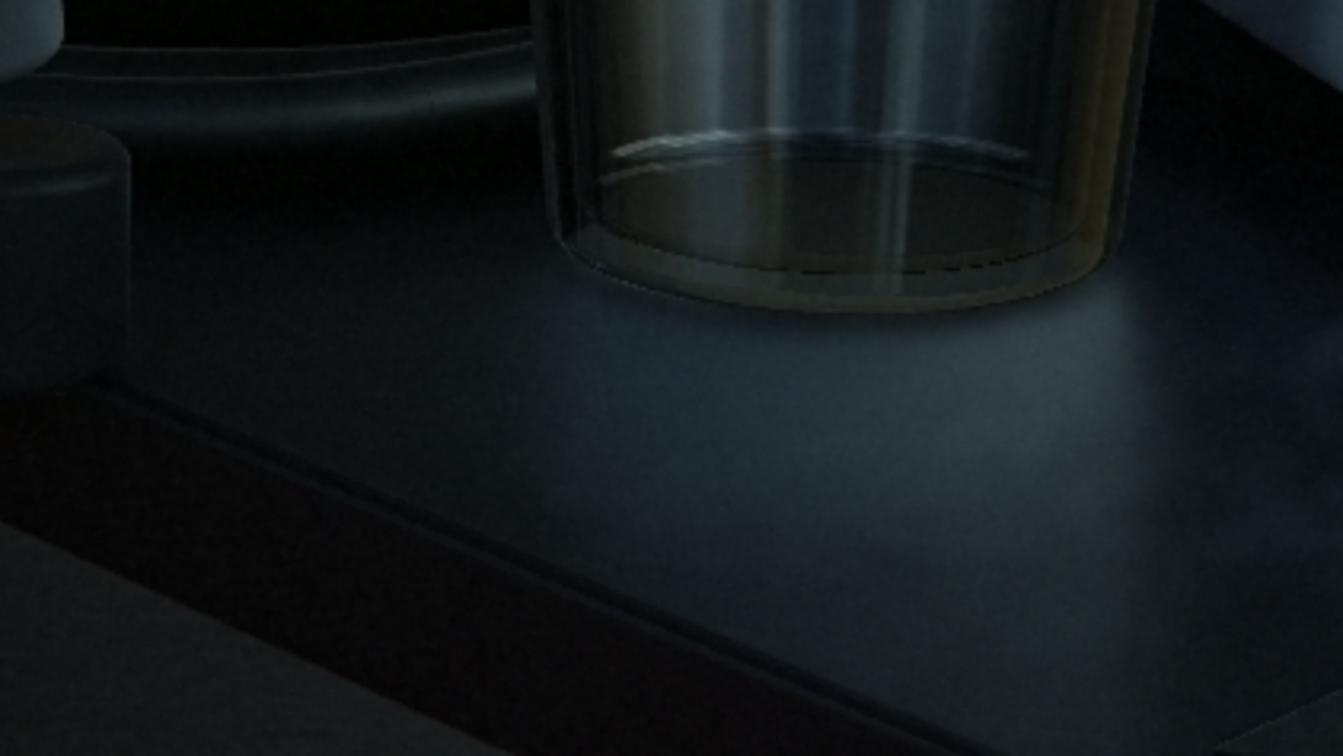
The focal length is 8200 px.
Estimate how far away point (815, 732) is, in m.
0.597
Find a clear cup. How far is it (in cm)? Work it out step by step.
Location: (709, 110)
Endpoints: (535, 59), (1147, 59)
Size in the image = 1147 - 535 = 612 px
True size ≈ 5.3 cm
Depth = focal length · true size / size in the image = 8200 · 5.3 / 612 = 71.0 cm
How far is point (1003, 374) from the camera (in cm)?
68.1
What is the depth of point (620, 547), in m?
0.628
